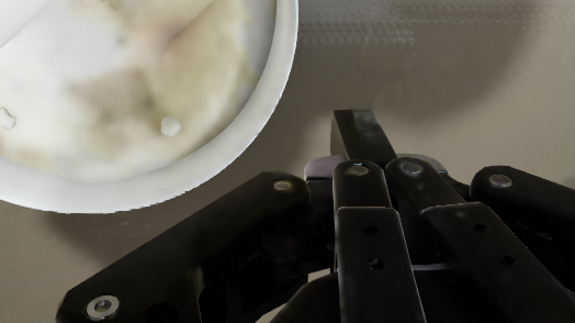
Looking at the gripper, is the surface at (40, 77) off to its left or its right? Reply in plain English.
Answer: Relative to the end effector, the surface at (40, 77) falls on the left.
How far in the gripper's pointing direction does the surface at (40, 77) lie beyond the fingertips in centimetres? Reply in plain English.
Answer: Along the gripper's pointing direction, the surface at (40, 77) lies ahead of the fingertips by 6.6 centimeters.
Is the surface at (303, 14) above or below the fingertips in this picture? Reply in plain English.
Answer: In the picture, the surface at (303, 14) is above the fingertips.
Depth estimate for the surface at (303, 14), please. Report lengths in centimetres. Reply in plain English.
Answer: The camera is separated from the surface at (303, 14) by 28.1 centimeters.
